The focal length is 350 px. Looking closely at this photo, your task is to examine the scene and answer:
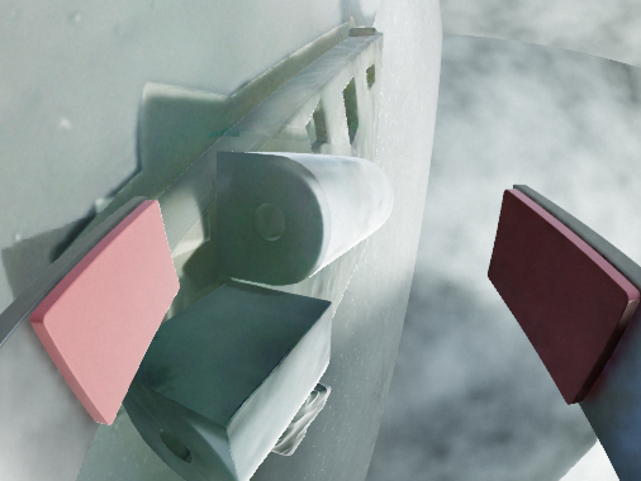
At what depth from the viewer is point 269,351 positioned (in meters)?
0.33

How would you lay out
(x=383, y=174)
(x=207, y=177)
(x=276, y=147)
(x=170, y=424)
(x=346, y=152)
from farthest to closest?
(x=346, y=152), (x=383, y=174), (x=276, y=147), (x=207, y=177), (x=170, y=424)

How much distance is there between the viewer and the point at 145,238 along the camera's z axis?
0.211 feet

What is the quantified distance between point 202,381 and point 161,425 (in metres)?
0.08

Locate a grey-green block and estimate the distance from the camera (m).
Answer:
(241,352), 0.327 m

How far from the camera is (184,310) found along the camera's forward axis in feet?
1.31

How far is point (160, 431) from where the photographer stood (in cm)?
29.4

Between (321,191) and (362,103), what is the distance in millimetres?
657

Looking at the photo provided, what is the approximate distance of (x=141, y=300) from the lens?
6.1cm

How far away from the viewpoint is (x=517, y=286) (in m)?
0.06

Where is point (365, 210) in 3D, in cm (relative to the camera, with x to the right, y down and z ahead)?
(6.4, -4.3, 49.4)

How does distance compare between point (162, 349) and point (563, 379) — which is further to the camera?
point (162, 349)

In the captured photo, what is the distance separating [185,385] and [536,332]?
295 mm

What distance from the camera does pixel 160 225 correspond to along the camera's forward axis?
0.234 ft

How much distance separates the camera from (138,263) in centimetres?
6.1

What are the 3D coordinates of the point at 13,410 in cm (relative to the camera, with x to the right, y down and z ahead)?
(-3.8, 2.0, 2.7)

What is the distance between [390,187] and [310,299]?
0.32 meters

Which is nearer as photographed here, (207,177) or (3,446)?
(3,446)
